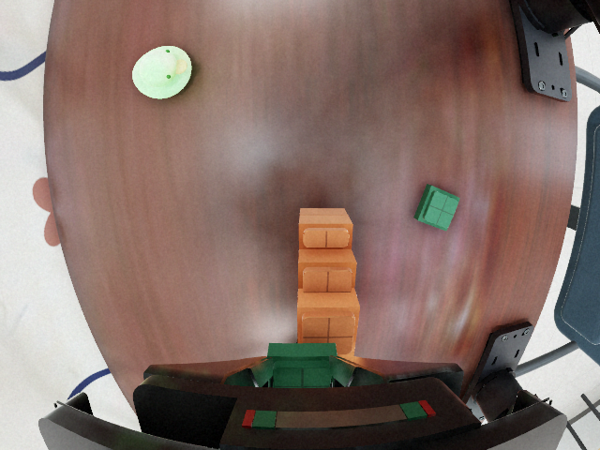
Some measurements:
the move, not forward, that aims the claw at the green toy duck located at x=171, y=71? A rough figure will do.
9 cm to the left and 18 cm up should do it.
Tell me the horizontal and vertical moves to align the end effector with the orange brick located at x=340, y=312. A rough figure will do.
Approximately 2 cm to the right and 3 cm up.
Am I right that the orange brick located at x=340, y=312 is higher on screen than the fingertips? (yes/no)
Yes.
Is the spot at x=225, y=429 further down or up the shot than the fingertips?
In the shot, the spot at x=225, y=429 appears further down.
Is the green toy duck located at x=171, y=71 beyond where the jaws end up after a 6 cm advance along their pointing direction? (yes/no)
no
